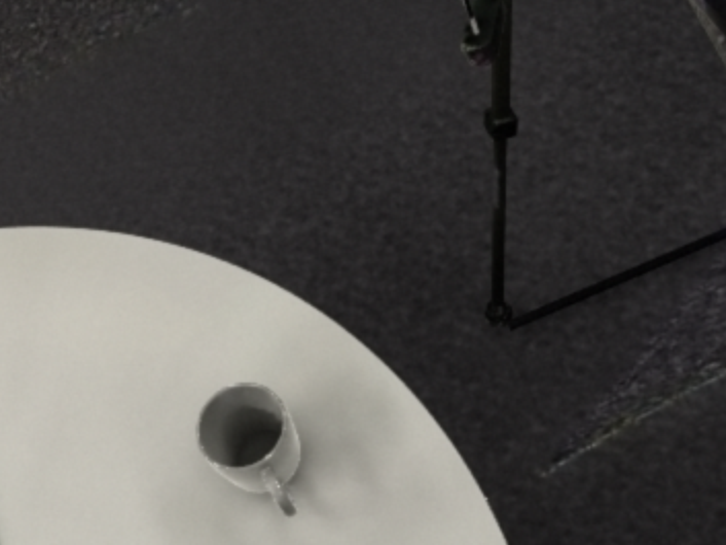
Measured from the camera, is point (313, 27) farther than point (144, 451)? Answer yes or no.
Yes
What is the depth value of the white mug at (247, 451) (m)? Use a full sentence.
The distance between the lens and the white mug at (247, 451) is 1.71 m.
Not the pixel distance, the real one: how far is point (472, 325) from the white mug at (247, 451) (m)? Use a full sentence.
Point (472, 325) and the white mug at (247, 451) sit about 0.88 m from each other.
